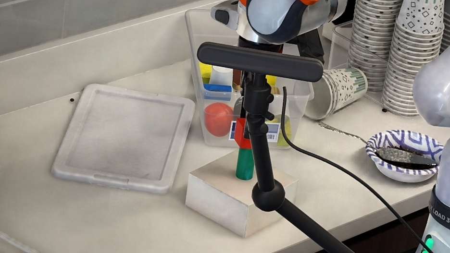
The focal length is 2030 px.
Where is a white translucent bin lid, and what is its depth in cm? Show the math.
Pixel: (101, 139)
Opposite edges: (67, 129), (183, 148)
Size in the image = √((183 - 67)² + (148 - 129)²) = 118 px
Actual size ≈ 20.5 cm
Distance from the camera = focal length · actual size / size in the image = 2030 · 20.5 / 118 = 352.7 cm
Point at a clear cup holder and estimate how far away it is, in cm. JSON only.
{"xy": [377, 67], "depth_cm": 377.8}
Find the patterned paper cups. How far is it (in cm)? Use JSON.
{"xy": [344, 82], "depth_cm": 371.9}
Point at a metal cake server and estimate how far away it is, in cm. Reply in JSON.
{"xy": [382, 152], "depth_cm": 358.0}
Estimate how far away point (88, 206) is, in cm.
335.1
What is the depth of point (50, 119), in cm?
358.8
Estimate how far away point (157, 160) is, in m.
3.498
